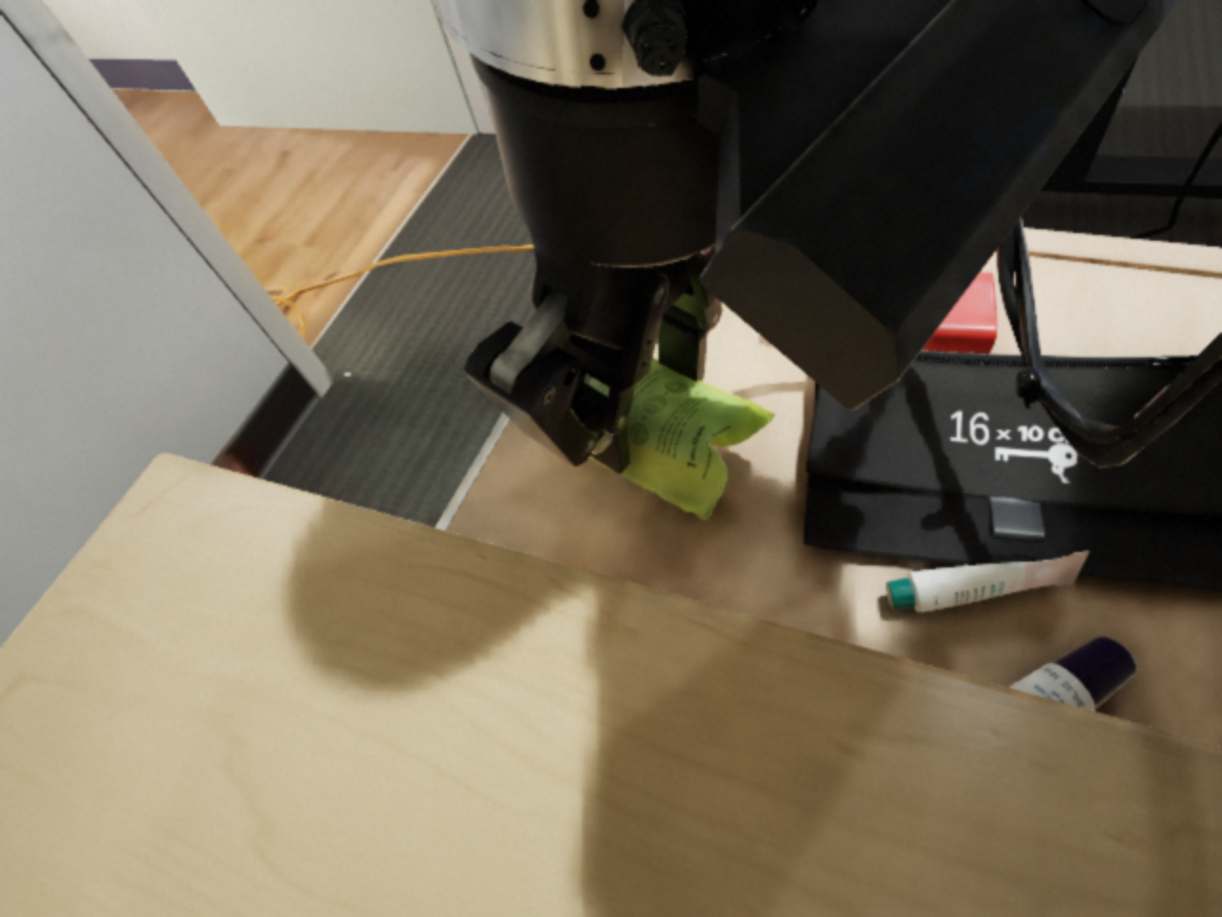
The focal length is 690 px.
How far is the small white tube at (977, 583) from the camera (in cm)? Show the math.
Physical span ≈ 6.2 cm
Endpoints: (914, 591), (1078, 572)
Apparent span = √((1078 - 914)² + (591 - 572)²) = 165 px
Distance from the camera = focal length · physical span / apparent span = 690 · 6.2 / 165 = 25.9 cm
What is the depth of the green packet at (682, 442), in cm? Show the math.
Physical span ≈ 5.4 cm
Endpoints: (655, 492), (713, 386)
Apparent span = √((713 - 655)² + (492 - 386)²) = 121 px
Distance from the camera = focal length · physical span / apparent span = 690 · 5.4 / 121 = 30.8 cm
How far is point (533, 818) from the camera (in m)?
0.19
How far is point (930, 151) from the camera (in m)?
0.12
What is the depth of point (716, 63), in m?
0.13
